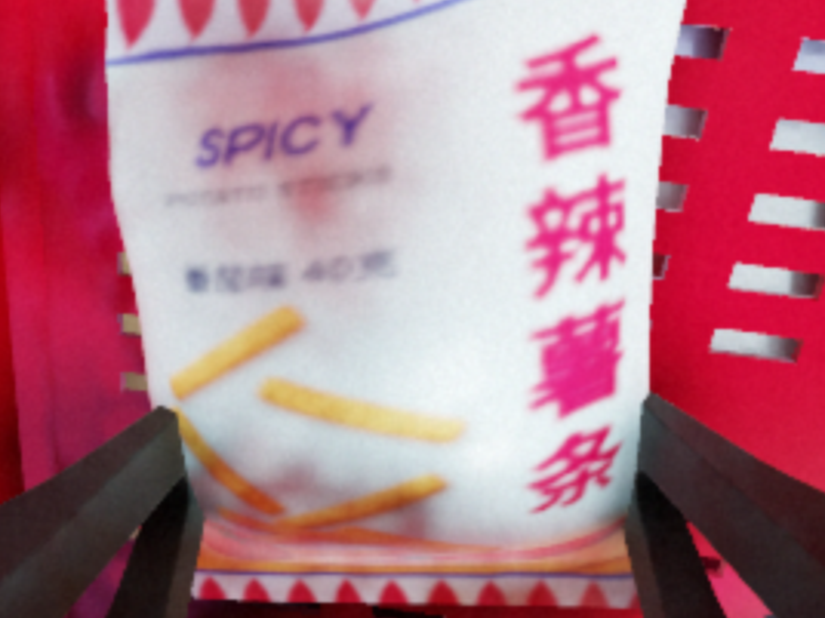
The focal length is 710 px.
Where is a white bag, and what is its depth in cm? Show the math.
Pixel: (401, 195)
Endpoints: (120, 226), (652, 236)
Span in the image = √((652 − 120)² + (236 − 226)²) = 532 px
Real span ≈ 7.4 cm
Distance from the camera = focal length × real span ÷ span in the image = 710 × 7.4 ÷ 532 = 9.9 cm
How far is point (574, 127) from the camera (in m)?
0.094
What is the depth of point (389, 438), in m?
0.090
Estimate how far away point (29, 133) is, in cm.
11.5
